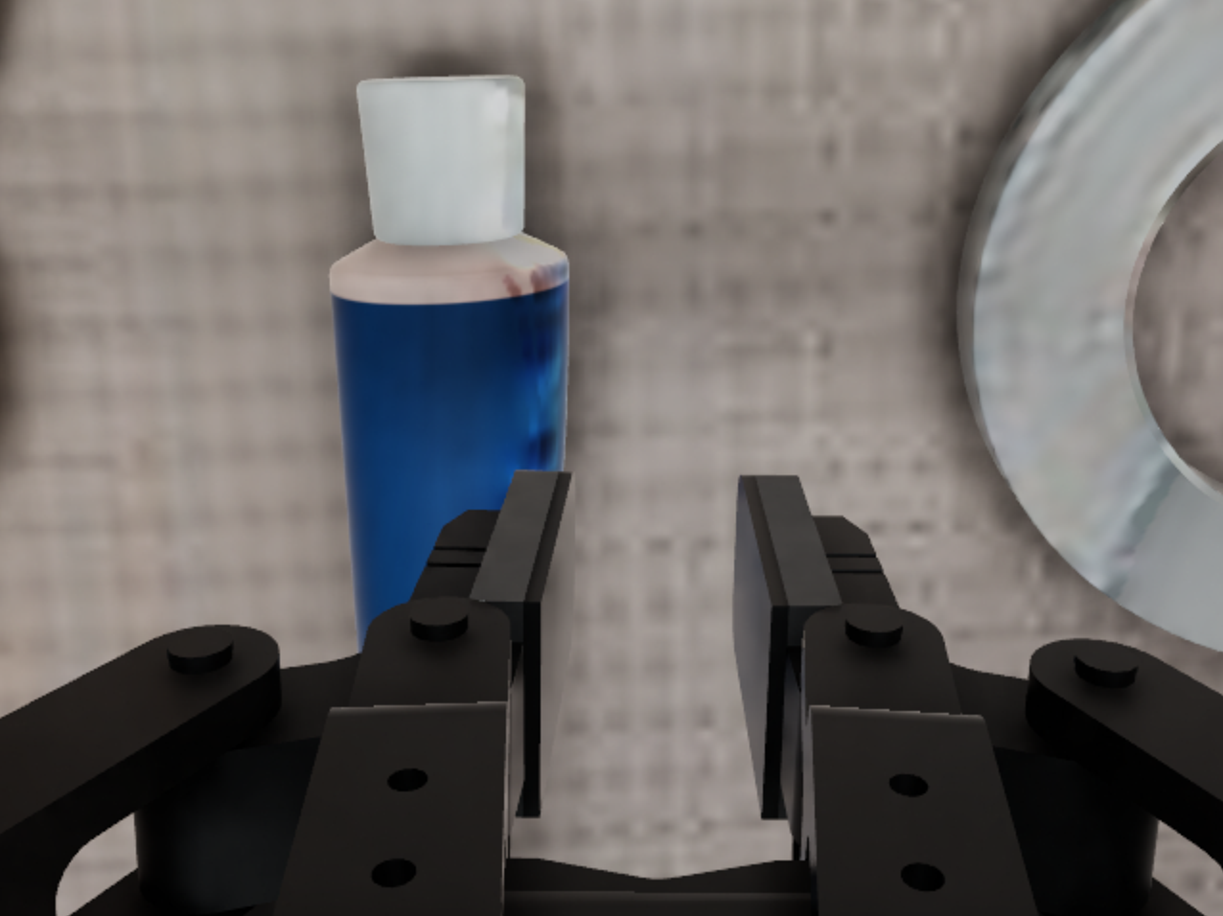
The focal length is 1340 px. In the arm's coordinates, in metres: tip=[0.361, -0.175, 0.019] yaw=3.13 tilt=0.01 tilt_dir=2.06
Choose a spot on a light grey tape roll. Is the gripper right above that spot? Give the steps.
Light grey tape roll: pixel (1055, 181)
Going straight down, the gripper lands at: (655, 377)
Error right in the image ≈ 0.062 m
Error up in the image ≈ 0.038 m
Image right, in the arm's axes = (cos(yaw), sin(yaw)) = (cos(3.13), sin(3.13)) = (-1.000, 0.012)
Image up, in the arm's axes = (-sin(yaw), cos(yaw)) = (-0.012, -1.000)
Move = error right · image right + error up · image up = 0.062 · (-1.000, 0.012) + 0.038 · (-0.012, -1.000) = (-0.062, -0.037) m
New position = tip + move = (0.361, -0.175) + (-0.062, -0.037) = (0.299, -0.212) m
Distance to move = √((-0.062)² + (-0.037)²) = 0.072 m
Lined up (within 0.02 m)? 0.072 ≥ 0.02, so no
